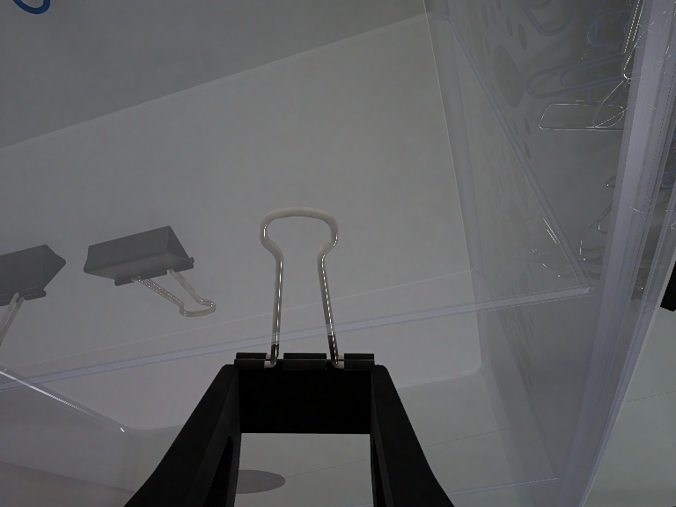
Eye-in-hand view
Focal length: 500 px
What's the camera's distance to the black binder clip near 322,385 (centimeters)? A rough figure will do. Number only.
12
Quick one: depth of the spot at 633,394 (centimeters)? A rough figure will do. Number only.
27
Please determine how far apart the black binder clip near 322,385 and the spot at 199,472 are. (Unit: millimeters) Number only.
37
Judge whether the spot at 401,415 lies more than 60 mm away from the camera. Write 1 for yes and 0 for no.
1
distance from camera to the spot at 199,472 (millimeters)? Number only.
88
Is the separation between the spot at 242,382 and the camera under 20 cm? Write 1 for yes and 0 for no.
1
